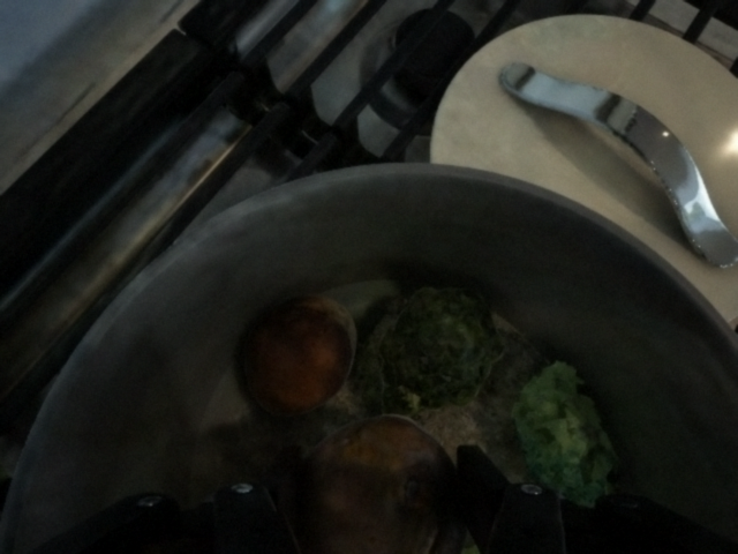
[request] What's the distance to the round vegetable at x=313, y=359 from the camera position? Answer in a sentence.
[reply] The distance between the lens and the round vegetable at x=313, y=359 is 7.0 in.
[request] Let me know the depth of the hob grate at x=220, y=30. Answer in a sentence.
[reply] The camera's distance to the hob grate at x=220, y=30 comes out to 10.8 in.
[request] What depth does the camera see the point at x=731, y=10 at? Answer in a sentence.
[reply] The depth of the point at x=731, y=10 is 11.4 in.
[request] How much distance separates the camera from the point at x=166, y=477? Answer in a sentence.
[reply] The camera's distance to the point at x=166, y=477 comes out to 7.2 in.
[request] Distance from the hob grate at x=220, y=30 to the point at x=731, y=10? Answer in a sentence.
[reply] Taking depth into account, the point at x=731, y=10 and the hob grate at x=220, y=30 are 12.9 in apart.
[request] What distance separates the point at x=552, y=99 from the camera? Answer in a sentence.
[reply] The camera's distance to the point at x=552, y=99 comes out to 9.4 in.
